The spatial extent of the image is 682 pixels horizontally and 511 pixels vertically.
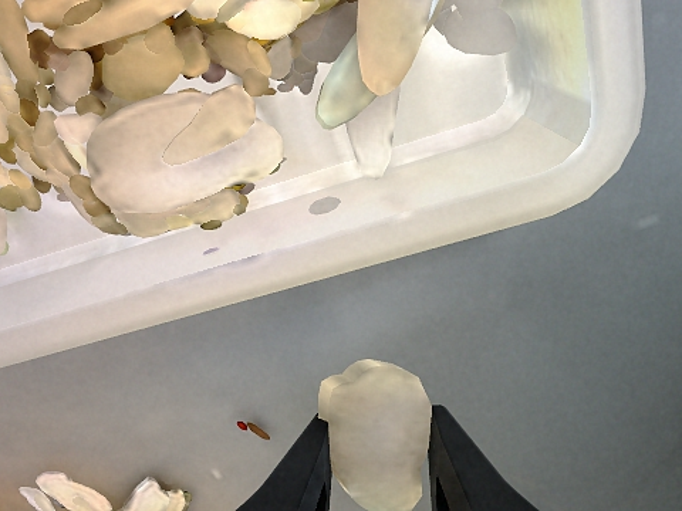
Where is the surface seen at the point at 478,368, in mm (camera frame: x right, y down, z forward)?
(54, 44, 178)

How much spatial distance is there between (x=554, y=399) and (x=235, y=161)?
15.1 centimetres

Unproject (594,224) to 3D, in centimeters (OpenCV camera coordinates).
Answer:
(8.5, -1.0, 15.0)

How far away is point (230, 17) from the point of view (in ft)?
0.341

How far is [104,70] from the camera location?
120 millimetres

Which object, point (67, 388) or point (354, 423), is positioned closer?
point (354, 423)

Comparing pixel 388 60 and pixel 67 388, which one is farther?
pixel 67 388

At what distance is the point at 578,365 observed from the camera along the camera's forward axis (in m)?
0.174

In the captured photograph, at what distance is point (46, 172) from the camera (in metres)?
0.141

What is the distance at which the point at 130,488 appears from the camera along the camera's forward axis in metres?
0.222

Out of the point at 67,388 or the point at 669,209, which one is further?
the point at 67,388

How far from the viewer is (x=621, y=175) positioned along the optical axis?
14.3 cm

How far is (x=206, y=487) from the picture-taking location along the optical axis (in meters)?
0.218

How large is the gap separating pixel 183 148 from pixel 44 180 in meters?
0.052

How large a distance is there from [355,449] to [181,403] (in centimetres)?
11.7

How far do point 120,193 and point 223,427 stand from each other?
116 millimetres

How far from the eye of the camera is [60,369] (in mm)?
195

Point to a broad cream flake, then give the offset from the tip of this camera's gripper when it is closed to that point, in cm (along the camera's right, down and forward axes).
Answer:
(370, 453), offset (-0.3, 0.4, -0.3)
